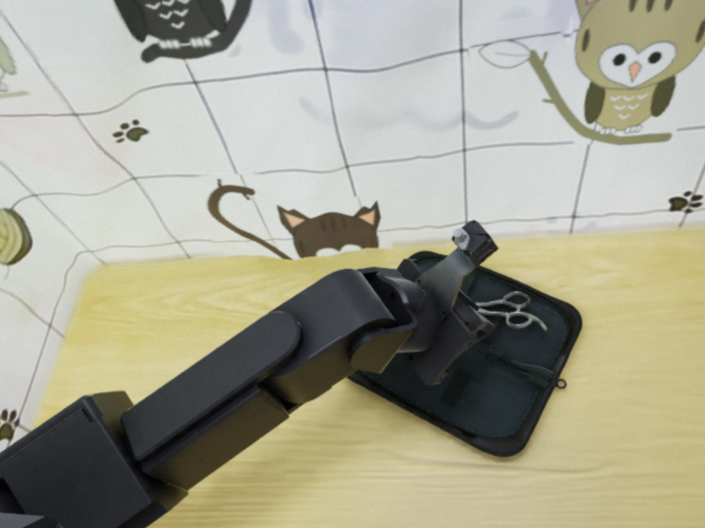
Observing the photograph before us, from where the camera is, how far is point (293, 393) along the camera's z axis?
47.3cm

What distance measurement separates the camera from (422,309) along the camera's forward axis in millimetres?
509

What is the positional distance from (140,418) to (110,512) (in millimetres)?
66

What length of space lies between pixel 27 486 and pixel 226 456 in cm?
13.9

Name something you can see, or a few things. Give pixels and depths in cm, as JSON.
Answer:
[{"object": "silver scissors", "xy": [503, 301], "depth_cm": 66.4}]

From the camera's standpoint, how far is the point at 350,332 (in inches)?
17.67

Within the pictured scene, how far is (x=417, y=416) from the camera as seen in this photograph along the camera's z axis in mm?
613

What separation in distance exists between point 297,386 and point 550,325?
1.042 feet

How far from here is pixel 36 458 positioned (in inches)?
16.88

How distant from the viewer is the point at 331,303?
46.7cm

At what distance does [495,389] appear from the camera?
2.036 ft

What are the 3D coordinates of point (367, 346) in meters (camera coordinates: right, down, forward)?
(0.011, 0.062, 0.456)

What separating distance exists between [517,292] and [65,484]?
18.64 inches

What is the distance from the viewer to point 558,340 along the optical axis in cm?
64.1

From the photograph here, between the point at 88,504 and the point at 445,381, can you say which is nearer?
the point at 88,504

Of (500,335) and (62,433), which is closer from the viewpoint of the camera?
(62,433)

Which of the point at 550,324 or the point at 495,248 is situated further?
the point at 550,324

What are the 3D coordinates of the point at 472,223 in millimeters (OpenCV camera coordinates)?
(99, -33, 498)
